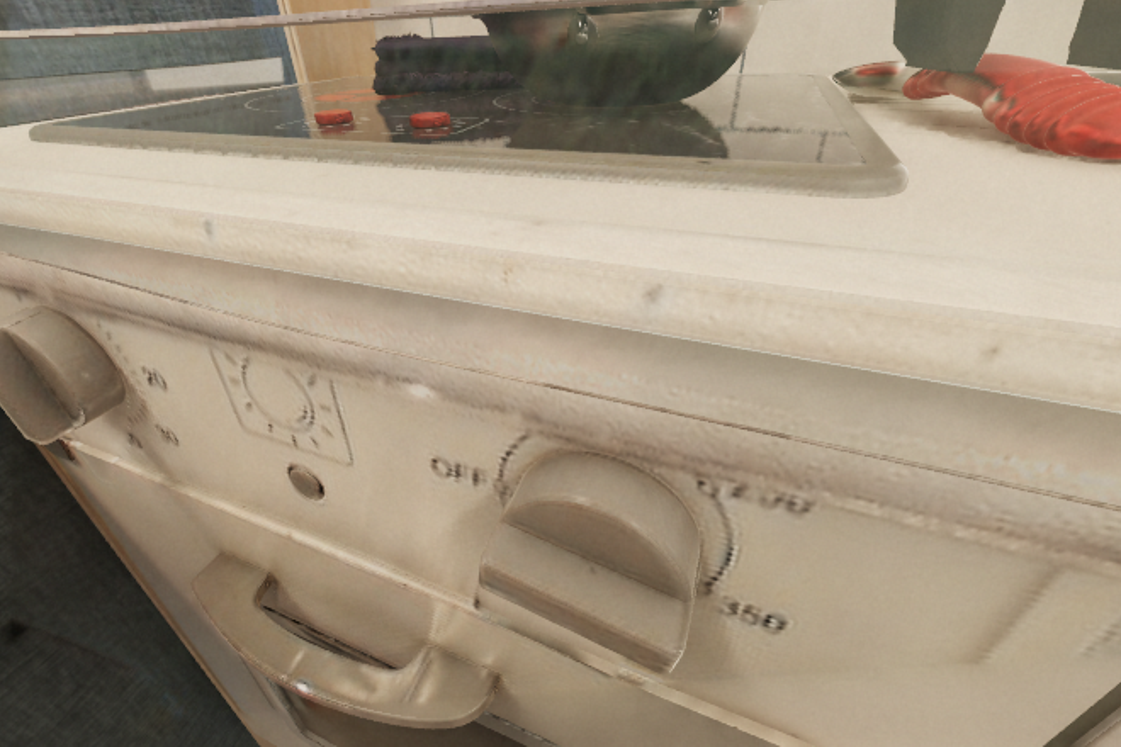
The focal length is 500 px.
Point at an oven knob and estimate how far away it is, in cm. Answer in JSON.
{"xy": [627, 564], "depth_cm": 9.3}
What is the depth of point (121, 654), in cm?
39.0
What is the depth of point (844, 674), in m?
0.106
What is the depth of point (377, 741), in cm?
27.2
